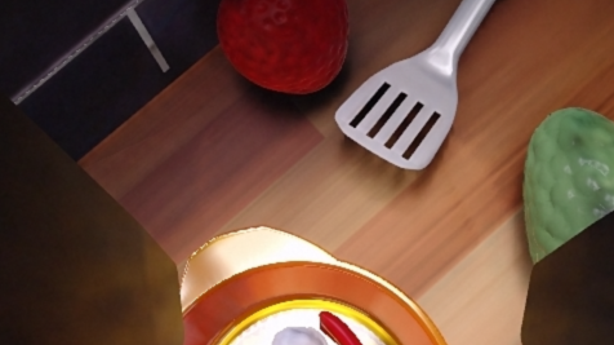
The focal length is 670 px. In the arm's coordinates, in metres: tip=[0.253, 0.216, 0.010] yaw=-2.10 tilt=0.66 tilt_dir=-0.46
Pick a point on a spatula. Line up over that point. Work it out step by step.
Spatula: pixel (439, 69)
Spot straight below the gripper: (352, 333)
Offset right in the picture ~ 0.029 m
Offset up in the picture ~ 0.087 m
Picture right, in the arm's axes = (cos(yaw), sin(yaw)) = (cos(-2.10), sin(-2.10)) = (-0.505, -0.863)
Picture up, in the arm's axes = (-sin(yaw), cos(yaw)) = (0.863, -0.505)
Move = offset right * picture right + offset up * picture up = 0.029 * (-0.505, -0.863) + 0.087 * (0.863, -0.505) = (0.060, -0.069) m
Goal = tip + move = (0.253, 0.216) + (0.060, -0.069) = (0.313, 0.147) m
Length of the move = sqrt(0.060**2 + (-0.069)**2) = 0.091 m
Lined up to begin with (within 0.02 m)? 0.091 >= 0.02, so no
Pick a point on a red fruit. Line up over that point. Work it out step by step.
Red fruit: pixel (283, 18)
Spot straight below the gripper: (352, 333)
Offset right in the picture ~ -0.019 m
Offset up in the picture ~ 0.085 m
Picture right, in the arm's axes = (cos(yaw), sin(yaw)) = (cos(-2.10), sin(-2.10)) = (-0.505, -0.863)
Picture up, in the arm's axes = (-sin(yaw), cos(yaw)) = (0.863, -0.505)
Move = offset right * picture right + offset up * picture up = -0.019 * (-0.505, -0.863) + 0.085 * (0.863, -0.505) = (0.083, -0.027) m
Goal = tip + move = (0.253, 0.216) + (0.083, -0.027) = (0.336, 0.189) m
Length of the move = sqrt(0.083**2 + (-0.027)**2) = 0.087 m
Lined up to begin with (within 0.02 m)? 0.087 >= 0.02, so no
